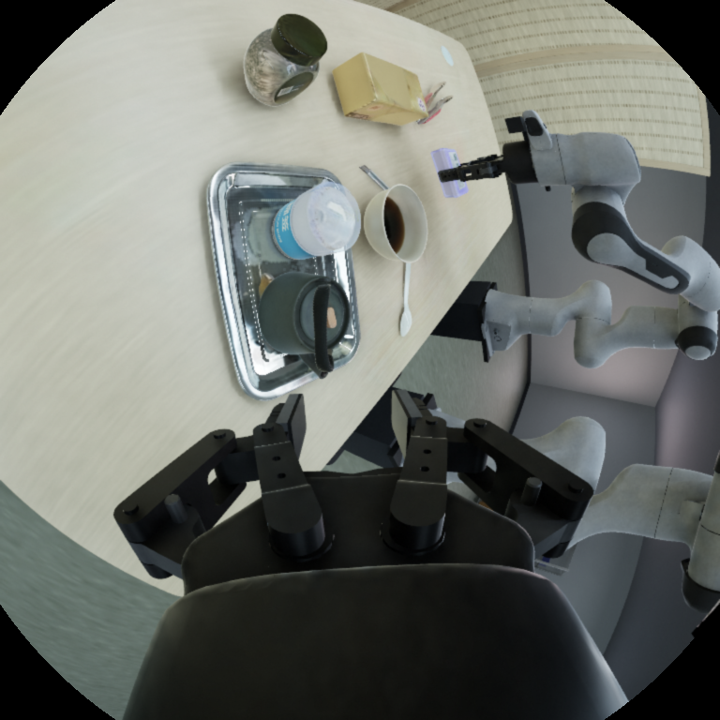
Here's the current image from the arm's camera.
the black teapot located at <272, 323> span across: 10.1 cm.
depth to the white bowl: 44.2 cm.
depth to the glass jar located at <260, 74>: 19.5 cm.
